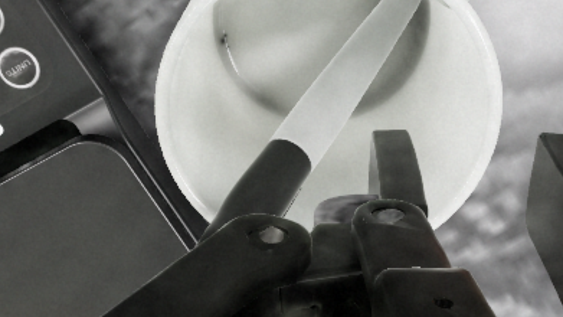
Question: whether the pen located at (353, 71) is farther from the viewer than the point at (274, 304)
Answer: Yes.

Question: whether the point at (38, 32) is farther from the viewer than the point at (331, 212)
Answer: Yes.

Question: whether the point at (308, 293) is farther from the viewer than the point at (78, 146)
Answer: No.

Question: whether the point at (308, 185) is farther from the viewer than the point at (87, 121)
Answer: No.

